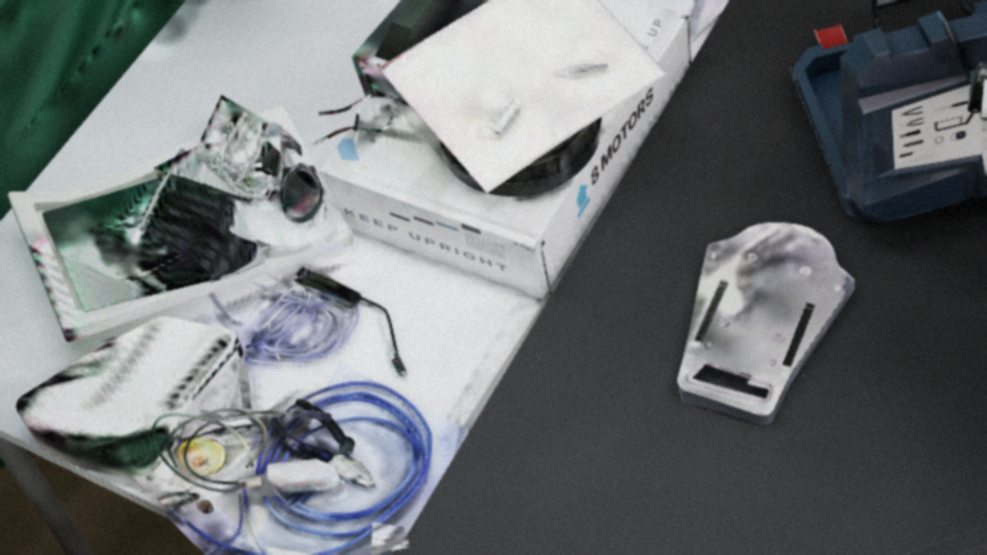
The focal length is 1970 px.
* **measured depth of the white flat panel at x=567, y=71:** 8.2 ft
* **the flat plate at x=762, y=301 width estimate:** 0.5 ft
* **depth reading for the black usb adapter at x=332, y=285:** 8.4 ft
